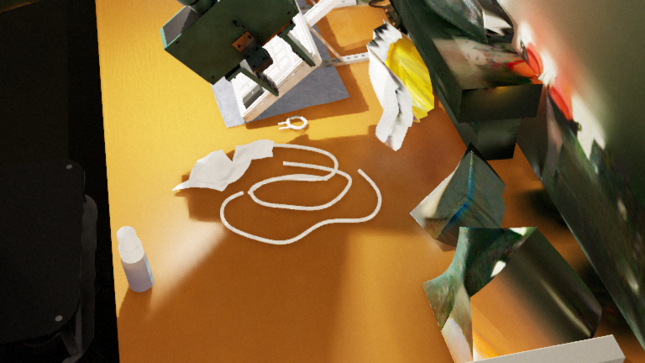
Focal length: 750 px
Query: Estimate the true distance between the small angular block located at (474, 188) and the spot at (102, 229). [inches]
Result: About 51.5 inches.
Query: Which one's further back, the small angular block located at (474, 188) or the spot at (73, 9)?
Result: The spot at (73, 9).
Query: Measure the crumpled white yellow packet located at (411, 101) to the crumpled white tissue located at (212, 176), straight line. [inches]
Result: About 11.5 inches.
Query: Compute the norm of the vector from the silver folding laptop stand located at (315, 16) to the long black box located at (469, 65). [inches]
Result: About 10.9 inches.
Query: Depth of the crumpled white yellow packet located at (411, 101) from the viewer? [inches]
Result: About 39.9 inches.
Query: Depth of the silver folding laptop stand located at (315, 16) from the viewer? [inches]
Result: About 44.8 inches.
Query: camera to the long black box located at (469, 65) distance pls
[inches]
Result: About 38.6 inches.
